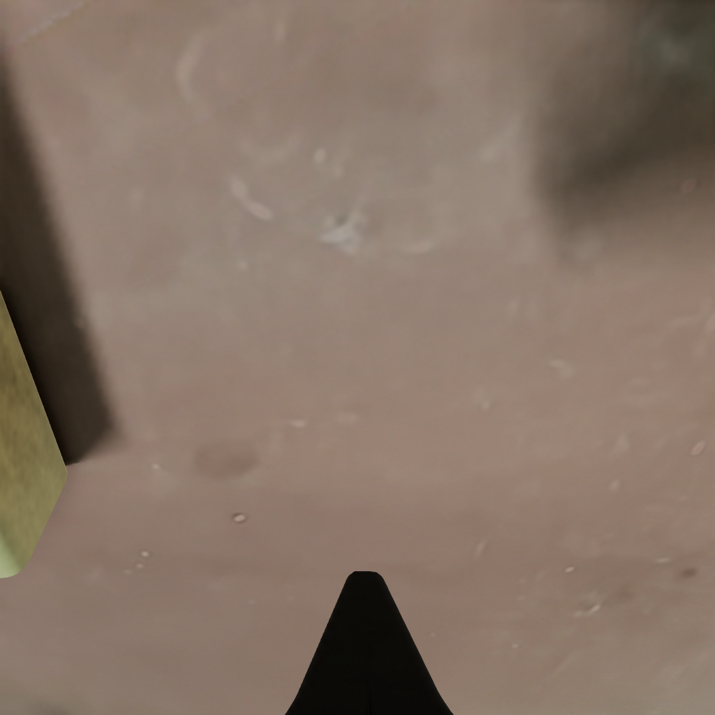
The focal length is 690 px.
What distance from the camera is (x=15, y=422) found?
0.17 m

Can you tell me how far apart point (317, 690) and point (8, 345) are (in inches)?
5.01

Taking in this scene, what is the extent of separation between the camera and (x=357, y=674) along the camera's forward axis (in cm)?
7.5

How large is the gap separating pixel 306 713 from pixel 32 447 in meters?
0.13

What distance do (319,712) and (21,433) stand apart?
0.13m

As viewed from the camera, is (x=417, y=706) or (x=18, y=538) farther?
(x=18, y=538)

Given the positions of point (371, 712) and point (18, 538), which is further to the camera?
point (18, 538)

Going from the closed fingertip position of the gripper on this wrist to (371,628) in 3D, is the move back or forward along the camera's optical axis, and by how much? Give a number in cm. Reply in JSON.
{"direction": "back", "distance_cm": 2.2}

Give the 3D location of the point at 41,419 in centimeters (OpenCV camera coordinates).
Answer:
(-8.2, 1.6, 18.1)

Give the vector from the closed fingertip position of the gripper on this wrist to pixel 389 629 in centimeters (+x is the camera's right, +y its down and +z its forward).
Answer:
(0.3, -0.4, -2.2)

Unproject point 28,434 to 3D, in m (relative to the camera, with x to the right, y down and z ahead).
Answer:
(-0.082, 0.019, 0.174)

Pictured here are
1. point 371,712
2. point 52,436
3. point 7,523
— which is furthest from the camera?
point 52,436

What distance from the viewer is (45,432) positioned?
0.18m

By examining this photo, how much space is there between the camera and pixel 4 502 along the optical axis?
0.16 m

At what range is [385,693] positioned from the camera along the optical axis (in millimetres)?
72

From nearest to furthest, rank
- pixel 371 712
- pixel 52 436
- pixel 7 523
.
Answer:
pixel 371 712 < pixel 7 523 < pixel 52 436

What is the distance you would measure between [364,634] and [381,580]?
0.02 m

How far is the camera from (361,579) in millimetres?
100

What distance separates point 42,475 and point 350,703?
13.8 centimetres

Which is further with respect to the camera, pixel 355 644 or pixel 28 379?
pixel 28 379

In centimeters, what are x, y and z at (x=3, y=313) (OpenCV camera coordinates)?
(-8.3, -1.0, 16.3)

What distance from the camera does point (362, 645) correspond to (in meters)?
0.08

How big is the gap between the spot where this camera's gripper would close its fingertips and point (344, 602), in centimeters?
1.6

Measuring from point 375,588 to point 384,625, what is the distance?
0.01m

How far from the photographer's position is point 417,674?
0.247 feet

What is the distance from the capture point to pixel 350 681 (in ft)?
0.24
